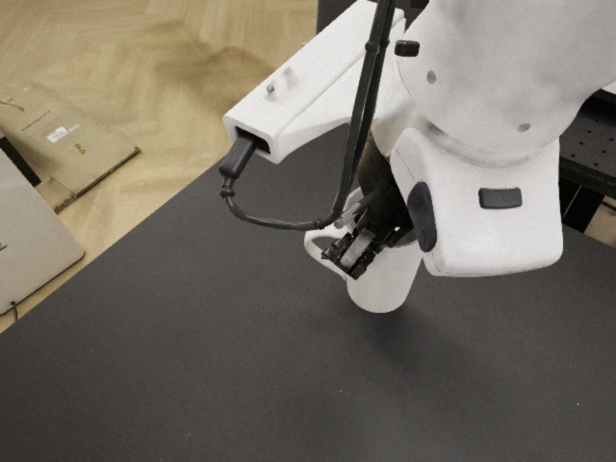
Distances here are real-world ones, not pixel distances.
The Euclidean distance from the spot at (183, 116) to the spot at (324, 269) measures 164.0 centimeters.
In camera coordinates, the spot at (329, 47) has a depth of 27.2 centimeters.
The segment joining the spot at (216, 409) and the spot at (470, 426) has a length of 26.6 centimeters.
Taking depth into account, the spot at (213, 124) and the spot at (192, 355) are 158.3 centimeters apart.
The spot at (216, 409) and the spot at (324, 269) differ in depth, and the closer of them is the spot at (216, 409).
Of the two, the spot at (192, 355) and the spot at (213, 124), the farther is the spot at (213, 124).
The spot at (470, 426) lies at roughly 46.4 centimeters from the camera.
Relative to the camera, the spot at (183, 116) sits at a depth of 202.5 centimeters.
